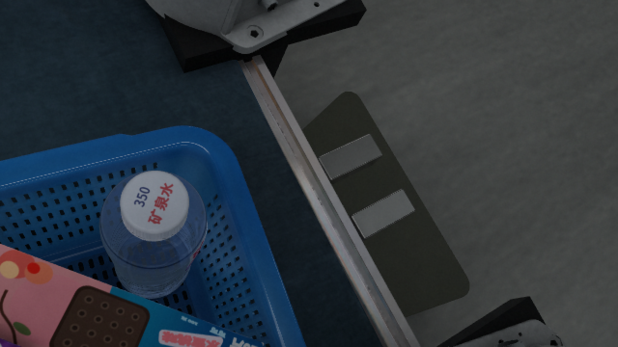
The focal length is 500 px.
The picture puts the spot at pixel (249, 3) at a depth of 45.4 cm.
The picture puts the spot at pixel (458, 33) at a depth of 162.0 cm.
The picture puts the spot at pixel (545, 306) at a depth of 137.0 cm.
